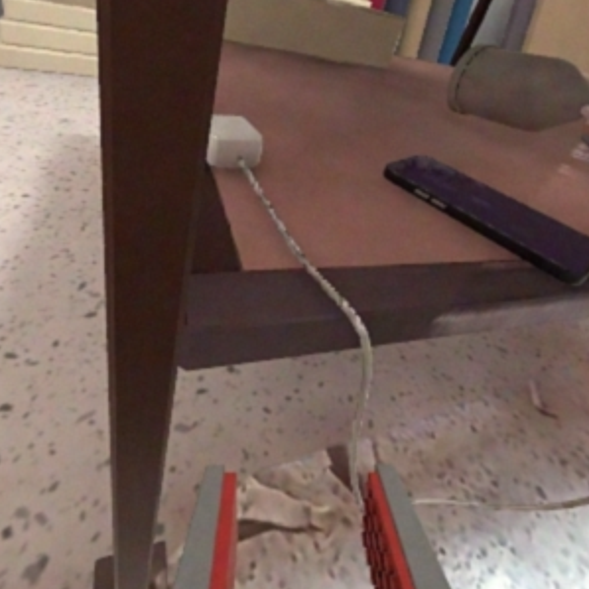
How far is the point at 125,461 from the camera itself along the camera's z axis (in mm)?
209

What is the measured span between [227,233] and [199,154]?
99mm

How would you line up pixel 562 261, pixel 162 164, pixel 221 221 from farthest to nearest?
1. pixel 562 261
2. pixel 221 221
3. pixel 162 164

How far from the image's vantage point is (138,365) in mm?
153

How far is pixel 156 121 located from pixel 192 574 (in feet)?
0.314

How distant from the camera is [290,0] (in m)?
0.524

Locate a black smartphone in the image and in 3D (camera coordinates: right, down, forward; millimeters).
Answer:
[461, 192], at (126, -88, 285)

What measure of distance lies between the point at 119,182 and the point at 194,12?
1.87 inches

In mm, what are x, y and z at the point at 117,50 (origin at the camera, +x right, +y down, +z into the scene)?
(-40, -55, 66)

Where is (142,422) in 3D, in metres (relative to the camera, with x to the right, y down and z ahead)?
(-0.074, 0.053, 0.186)

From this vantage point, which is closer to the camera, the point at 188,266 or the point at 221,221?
the point at 188,266

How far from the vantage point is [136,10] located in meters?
0.062

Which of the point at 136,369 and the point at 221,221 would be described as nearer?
the point at 136,369

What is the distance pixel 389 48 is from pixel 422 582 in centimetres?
80.6

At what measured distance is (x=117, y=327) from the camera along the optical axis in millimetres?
133

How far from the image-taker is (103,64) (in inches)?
2.72

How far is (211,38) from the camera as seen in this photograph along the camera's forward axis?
0.232 feet

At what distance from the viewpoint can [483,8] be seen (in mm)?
904
